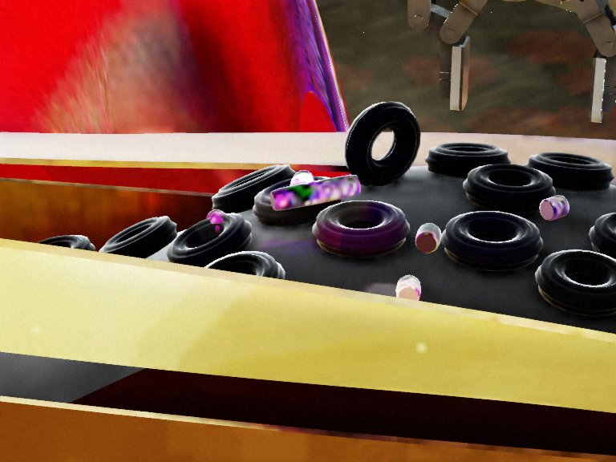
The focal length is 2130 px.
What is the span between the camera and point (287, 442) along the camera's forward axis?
1.078 m

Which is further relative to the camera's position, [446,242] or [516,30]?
[516,30]

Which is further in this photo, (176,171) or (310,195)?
(176,171)

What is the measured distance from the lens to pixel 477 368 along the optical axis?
1.017 metres

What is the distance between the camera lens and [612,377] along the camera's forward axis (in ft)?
3.267

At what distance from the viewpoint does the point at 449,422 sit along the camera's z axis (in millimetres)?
1096

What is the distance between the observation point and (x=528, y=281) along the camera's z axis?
1112 millimetres

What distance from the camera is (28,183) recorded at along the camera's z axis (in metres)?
1.337

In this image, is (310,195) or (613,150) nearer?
(310,195)

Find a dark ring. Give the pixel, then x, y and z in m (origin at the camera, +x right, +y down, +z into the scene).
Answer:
(520, 197), at (0.118, -0.018, 1.177)

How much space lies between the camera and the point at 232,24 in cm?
147.5

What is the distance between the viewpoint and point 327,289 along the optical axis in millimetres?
959

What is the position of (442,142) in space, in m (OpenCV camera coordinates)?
(0.088, -0.058, 1.395)

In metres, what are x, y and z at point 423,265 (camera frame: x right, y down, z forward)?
(0.061, 0.018, 1.125)

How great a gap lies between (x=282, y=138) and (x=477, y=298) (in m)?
0.359

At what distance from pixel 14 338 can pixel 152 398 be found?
88mm

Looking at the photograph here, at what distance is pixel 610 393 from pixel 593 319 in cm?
6.7

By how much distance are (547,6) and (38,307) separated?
150.6 centimetres
